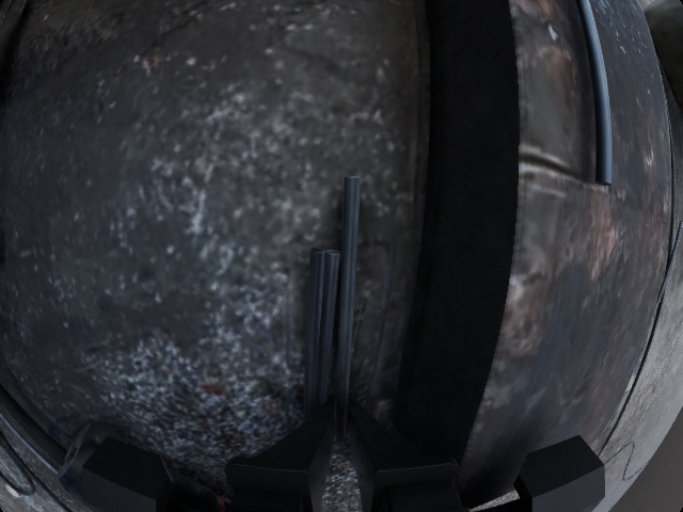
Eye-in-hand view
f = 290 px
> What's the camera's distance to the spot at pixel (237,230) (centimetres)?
11.3 centimetres
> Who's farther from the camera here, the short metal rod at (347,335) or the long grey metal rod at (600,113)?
the short metal rod
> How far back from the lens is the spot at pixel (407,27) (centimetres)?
10.6 centimetres
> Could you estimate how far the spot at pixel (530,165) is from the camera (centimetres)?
6.4 centimetres
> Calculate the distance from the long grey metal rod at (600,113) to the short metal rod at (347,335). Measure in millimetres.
131 millimetres
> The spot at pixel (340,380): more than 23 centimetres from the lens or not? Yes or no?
no
